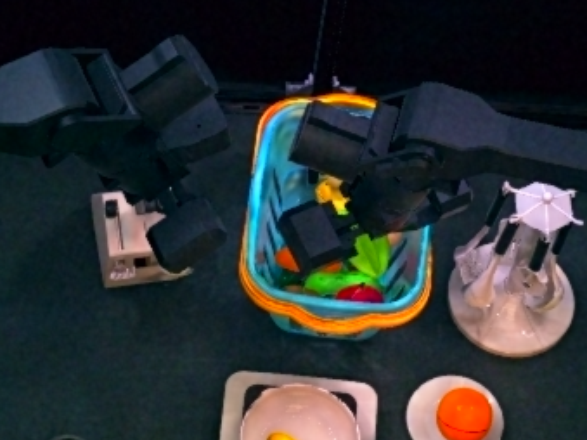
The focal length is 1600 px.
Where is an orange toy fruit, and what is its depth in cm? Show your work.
Pixel: (473, 409)
Edges: (438, 409), (491, 409)
Apparent size = 491 - 438 = 53 px
Physical size ≈ 5.4 cm
Depth = focal length · physical size / apparent size = 1600 · 5.4 / 53 = 163.0 cm
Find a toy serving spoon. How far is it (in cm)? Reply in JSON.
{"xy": [483, 290], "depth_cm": 166.3}
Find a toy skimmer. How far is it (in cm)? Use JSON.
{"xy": [464, 267], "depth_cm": 169.8}
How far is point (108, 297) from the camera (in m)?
1.686
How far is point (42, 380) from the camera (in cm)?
162.8
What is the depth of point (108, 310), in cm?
167.8
